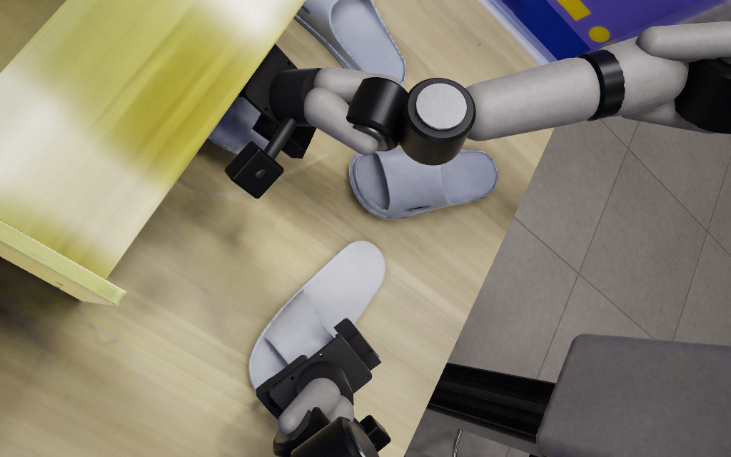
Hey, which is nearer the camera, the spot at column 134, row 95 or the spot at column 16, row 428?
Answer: The spot at column 134, row 95 sits closer.
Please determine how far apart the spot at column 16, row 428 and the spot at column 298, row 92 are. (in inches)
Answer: They're about 18.5 inches apart.
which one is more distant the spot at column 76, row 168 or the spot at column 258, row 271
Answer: The spot at column 258, row 271 lies farther out.
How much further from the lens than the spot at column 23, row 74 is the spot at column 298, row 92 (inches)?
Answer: It's 4.0 inches deeper.
